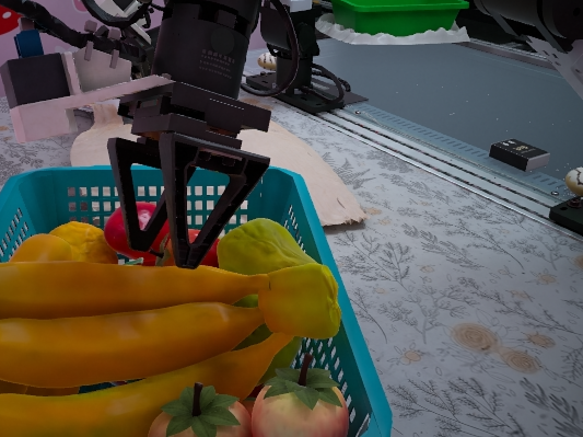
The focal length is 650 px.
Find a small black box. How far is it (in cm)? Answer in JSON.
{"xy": [529, 153], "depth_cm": 86.4}
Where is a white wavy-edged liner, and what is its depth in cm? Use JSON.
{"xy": [348, 36], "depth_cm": 146.0}
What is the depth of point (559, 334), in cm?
56.2
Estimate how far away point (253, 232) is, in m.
0.472
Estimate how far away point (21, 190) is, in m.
0.568
